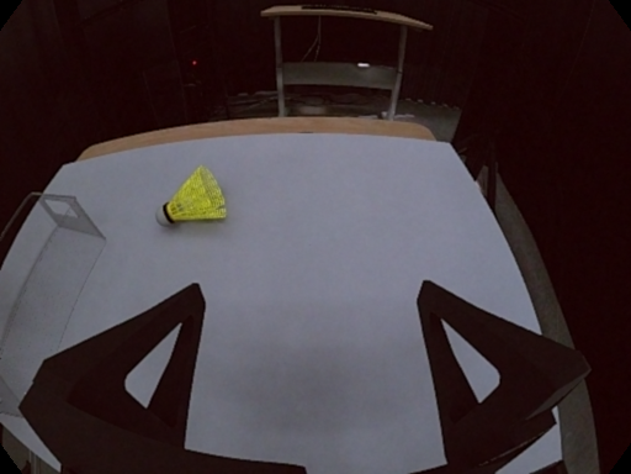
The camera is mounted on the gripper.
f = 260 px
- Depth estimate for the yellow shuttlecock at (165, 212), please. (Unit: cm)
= 24.9
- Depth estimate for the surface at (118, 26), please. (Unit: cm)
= 74.4
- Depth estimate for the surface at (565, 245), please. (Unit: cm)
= 82.6
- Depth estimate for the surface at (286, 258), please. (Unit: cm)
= 24.8
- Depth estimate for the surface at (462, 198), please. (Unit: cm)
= 31.1
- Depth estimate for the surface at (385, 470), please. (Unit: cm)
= 13.5
